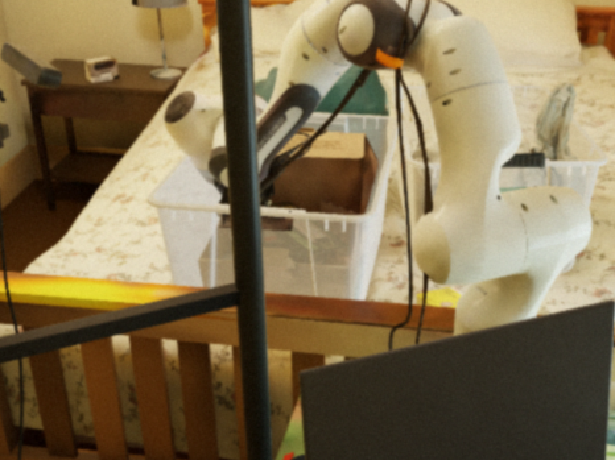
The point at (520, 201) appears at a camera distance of 1.10 metres.
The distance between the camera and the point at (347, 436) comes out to 0.77 metres.
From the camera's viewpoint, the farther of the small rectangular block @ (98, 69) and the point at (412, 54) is the small rectangular block @ (98, 69).
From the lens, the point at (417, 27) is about 1.14 metres away.
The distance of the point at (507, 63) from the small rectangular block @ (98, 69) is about 1.59 metres.
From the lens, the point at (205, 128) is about 1.49 metres away.
